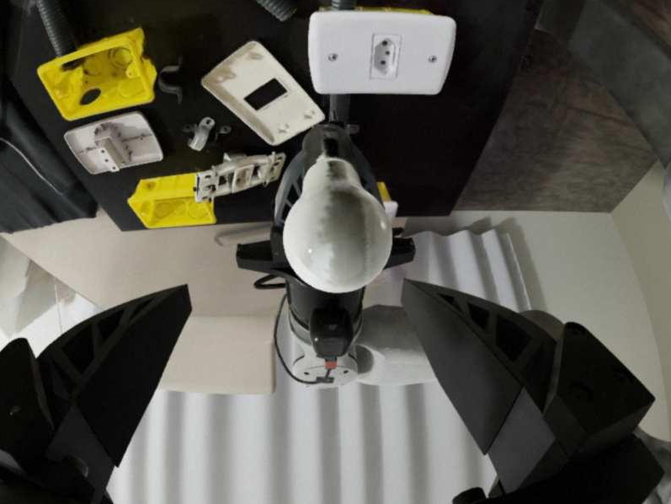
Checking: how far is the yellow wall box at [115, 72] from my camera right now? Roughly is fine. It's 0.25 meters away.
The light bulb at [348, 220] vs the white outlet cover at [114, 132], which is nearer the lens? The light bulb, I think.
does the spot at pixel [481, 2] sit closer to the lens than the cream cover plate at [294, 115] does yes
